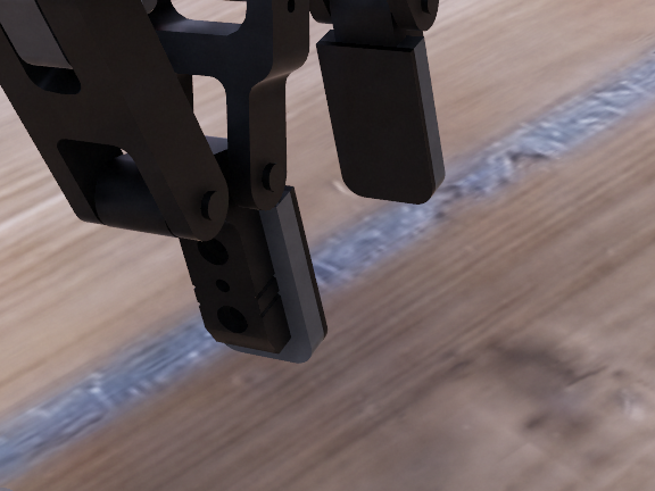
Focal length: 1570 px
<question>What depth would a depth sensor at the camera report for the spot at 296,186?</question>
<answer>Roughly 0.487 m.</answer>
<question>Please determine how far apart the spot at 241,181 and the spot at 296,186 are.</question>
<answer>Roughly 0.219 m.</answer>
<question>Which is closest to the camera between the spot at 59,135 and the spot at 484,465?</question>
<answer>The spot at 59,135.</answer>
